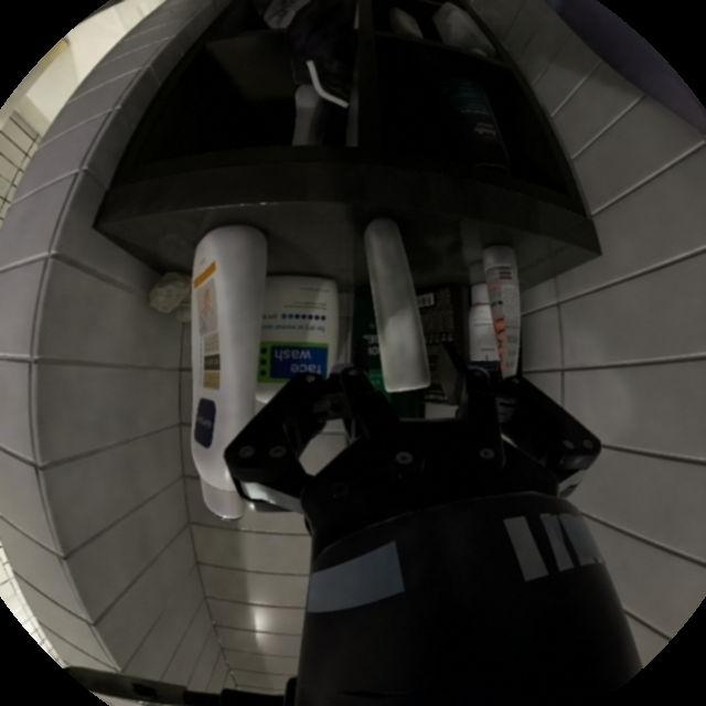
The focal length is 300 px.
Checking the white tube at 506,281 against the dark bottle at 468,135, the one with less depth is the white tube.
Measured from the camera, the farther of the white container at 386,259 and the dark cloth at 323,61 is the dark cloth.
The white container at 386,259 and the white tube at 506,281 are 10.7 centimetres apart.
Measured in 3D, the distance from the white bottle at 225,386 to the dark cloth at 323,61 is 36.8 centimetres.
The white bottle at 225,386 lies at roughly 18.2 centimetres from the camera.
